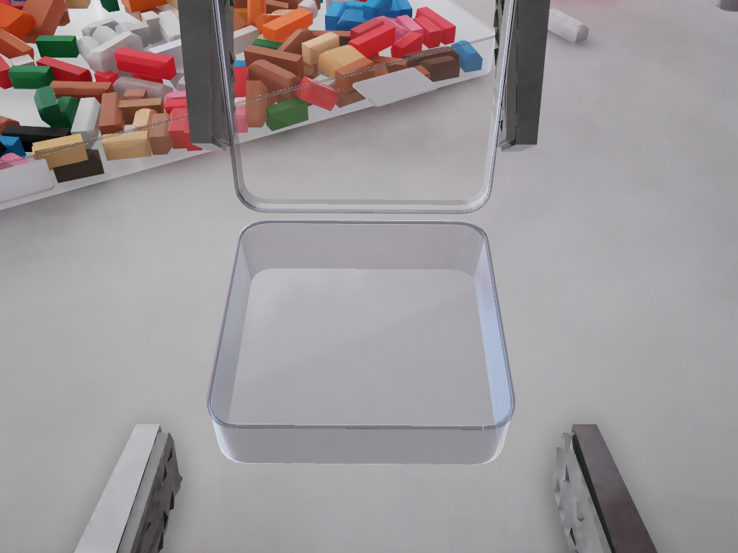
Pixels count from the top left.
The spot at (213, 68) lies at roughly 14.9 cm from the camera.
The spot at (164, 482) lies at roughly 12.9 cm from the camera.
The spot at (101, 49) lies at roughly 26.1 cm from the camera.
